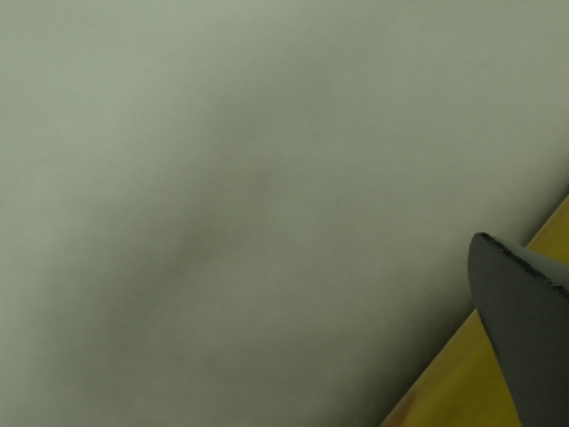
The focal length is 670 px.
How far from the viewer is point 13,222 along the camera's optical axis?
157 mm

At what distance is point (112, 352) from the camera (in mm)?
163

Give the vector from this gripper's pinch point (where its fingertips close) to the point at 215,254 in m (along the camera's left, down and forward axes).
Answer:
(0.006, 0.005, 0.072)

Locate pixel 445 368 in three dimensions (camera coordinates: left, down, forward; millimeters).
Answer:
(-35, 34, 147)

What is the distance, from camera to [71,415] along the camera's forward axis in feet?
0.541

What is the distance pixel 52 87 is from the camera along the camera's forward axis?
0.500 ft

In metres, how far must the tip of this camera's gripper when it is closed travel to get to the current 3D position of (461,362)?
0.077

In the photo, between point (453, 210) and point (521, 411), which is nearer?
point (521, 411)

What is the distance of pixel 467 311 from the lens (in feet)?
0.548

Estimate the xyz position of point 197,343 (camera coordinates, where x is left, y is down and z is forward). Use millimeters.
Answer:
(21, 32, 164)

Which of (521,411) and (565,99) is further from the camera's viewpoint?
(565,99)

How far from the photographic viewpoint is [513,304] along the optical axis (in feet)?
0.233

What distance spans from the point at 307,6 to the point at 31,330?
100 millimetres

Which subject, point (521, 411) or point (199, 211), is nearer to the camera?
point (521, 411)

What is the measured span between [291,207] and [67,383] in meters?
0.070

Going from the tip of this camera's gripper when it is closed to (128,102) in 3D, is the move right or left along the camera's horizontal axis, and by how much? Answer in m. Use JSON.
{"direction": "left", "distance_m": 0.025}

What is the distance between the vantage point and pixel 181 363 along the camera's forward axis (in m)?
0.165

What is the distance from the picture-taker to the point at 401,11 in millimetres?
155

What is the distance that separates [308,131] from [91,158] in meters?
0.051

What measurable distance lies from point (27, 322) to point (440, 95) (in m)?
0.112

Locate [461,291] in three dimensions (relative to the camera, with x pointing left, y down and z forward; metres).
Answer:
(-0.043, 0.019, 0.166)

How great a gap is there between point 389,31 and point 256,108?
35 mm

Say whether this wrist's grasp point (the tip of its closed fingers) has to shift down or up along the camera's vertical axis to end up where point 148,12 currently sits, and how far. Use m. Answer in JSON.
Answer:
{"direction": "up", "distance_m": 0.050}

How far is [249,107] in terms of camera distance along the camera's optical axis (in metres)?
0.156

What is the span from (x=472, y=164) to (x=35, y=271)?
107mm
